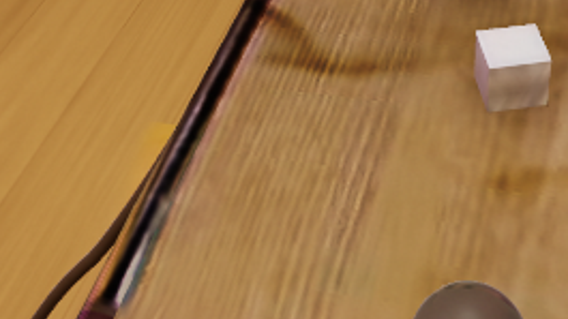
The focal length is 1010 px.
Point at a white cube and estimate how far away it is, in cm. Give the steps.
Pixel: (526, 73)
Edge pixels: (507, 28), (517, 108)
Apparent span = √((517 - 507)² + (108 - 28)²) = 81 px
Actual span ≈ 1.5 cm
Depth = focal length × actual span / apparent span = 1010 × 1.5 / 81 = 18.7 cm
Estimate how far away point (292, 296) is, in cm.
15.2
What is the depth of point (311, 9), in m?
0.207
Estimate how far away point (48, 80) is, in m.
1.386
